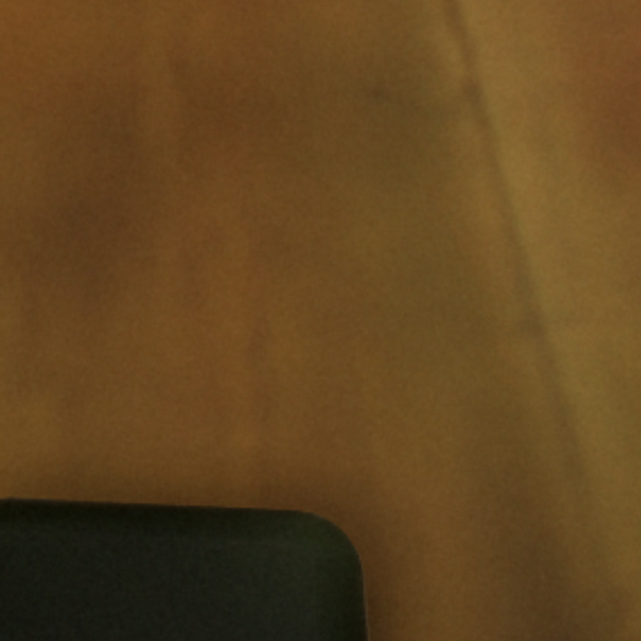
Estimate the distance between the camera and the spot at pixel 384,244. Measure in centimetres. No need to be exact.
13 cm

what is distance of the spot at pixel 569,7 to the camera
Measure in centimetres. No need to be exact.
14 cm

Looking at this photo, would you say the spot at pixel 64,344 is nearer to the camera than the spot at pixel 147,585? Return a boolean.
false

